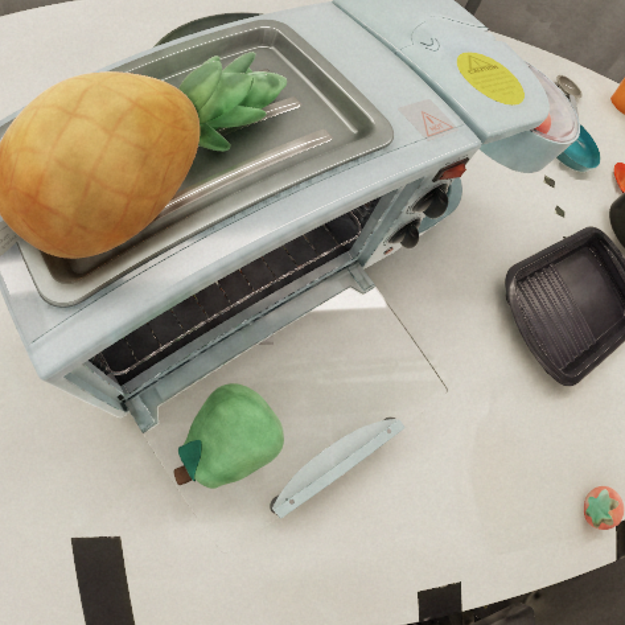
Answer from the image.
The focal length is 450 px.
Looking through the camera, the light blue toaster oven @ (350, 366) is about 38.2 centimetres away.
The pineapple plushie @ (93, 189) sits 15.8 centimetres from the camera.
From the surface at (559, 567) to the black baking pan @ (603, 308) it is 34.1 centimetres.
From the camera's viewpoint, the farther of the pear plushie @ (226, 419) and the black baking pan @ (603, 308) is the black baking pan.
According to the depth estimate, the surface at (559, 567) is 39.4 centimetres from the camera.
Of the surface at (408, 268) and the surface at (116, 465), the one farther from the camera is the surface at (408, 268).
